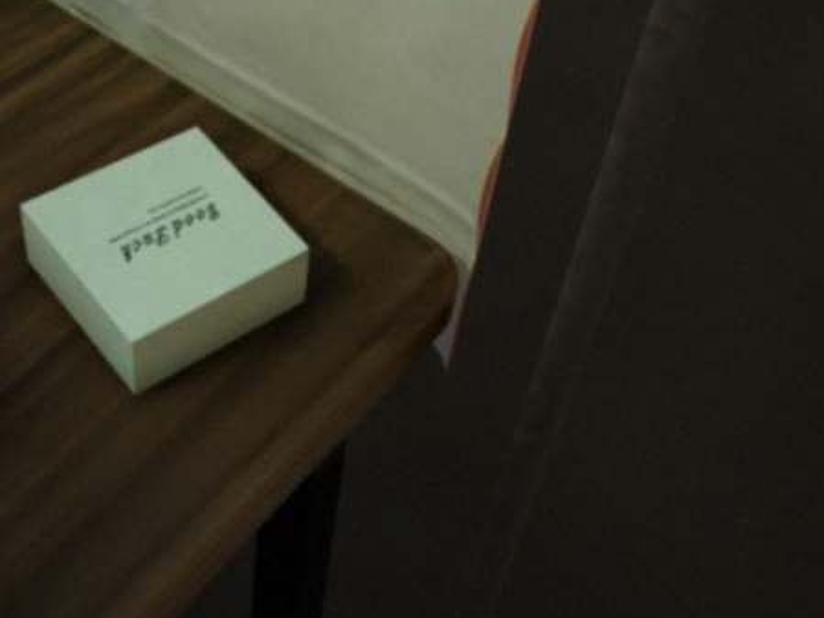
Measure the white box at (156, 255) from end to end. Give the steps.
Physical size: about 8.4 cm
Edge pixels: (66, 306), (262, 197)
Size in pixels = sqrt((262 - 66)^2 + (306 - 197)^2) = 224 px
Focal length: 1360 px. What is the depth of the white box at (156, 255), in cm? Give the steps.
Distance = focal length * physical size / size in pixels = 1360 * 8.4 / 224 = 51.0 cm
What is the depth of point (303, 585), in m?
0.722
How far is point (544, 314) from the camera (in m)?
1.508
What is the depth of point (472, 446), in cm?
137.9
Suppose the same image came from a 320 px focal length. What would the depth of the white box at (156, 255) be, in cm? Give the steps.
Distance = focal length * physical size / size in pixels = 320 * 8.4 / 224 = 12.0 cm
